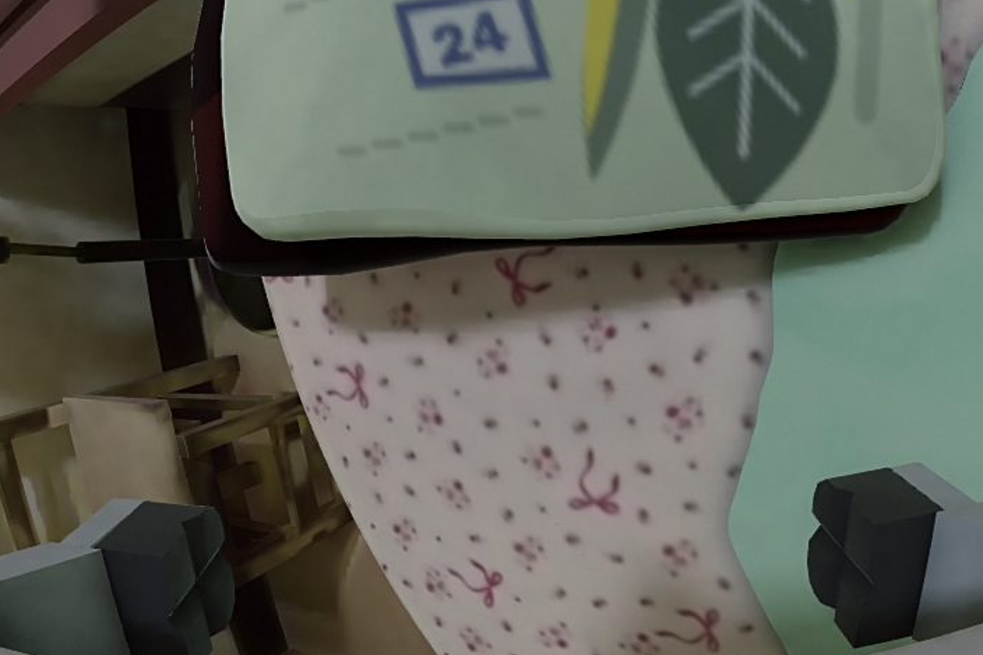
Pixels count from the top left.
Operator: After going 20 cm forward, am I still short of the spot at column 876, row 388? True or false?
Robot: False
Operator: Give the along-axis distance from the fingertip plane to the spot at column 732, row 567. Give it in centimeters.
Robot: 16.2
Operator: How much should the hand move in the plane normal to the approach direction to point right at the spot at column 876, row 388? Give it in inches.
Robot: right 4.9 and down 0.9
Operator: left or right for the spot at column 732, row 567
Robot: right
